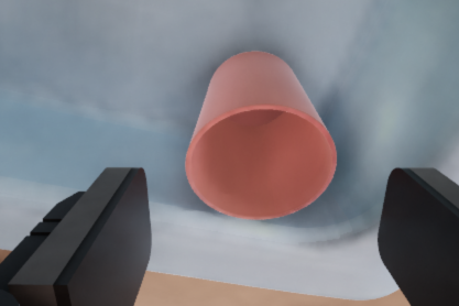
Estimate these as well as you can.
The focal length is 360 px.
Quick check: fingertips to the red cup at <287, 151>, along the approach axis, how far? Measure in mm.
That'd be 60 mm.
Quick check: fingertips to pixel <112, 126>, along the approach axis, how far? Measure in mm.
That'd be 74 mm.
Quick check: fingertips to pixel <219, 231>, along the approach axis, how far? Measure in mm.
That'd be 37 mm.
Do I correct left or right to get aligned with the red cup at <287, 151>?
Right for the red cup at <287, 151>.
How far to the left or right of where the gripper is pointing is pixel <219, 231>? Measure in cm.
Roughly 1.1 cm to the left for pixel <219, 231>.
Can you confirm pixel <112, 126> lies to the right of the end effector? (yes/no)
No
